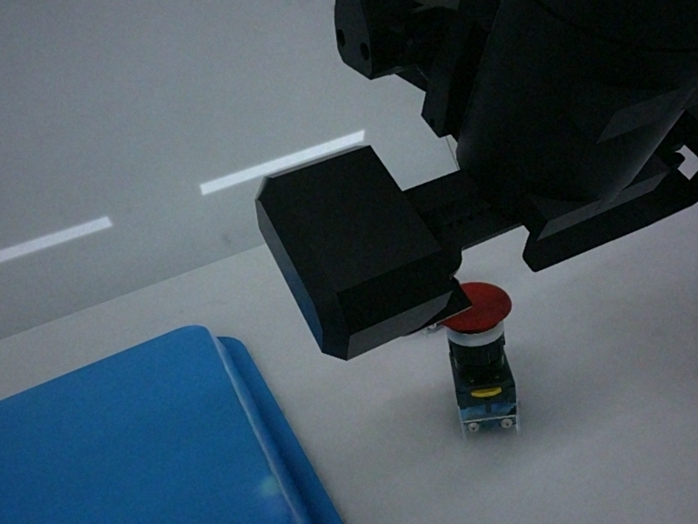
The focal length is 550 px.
Given the red button near <486, 382> and the spot at pixel <253, 1>, return the one farther from the camera. The spot at pixel <253, 1>
So how far away from us is the spot at pixel <560, 182> in this picture? (in cm) 15.5cm
Distance of the spot at pixel <420, 436> from the lens? (in cm) 31.1cm
depth from camera for the spot at pixel <387, 425>
(in cm) 32.4cm
Give the depth of the spot at pixel <534, 518> relative to the camera. (in cm) 25.2cm
I want to know how far the spot at pixel <377, 47> is from the camera. (in cm) 17.6cm
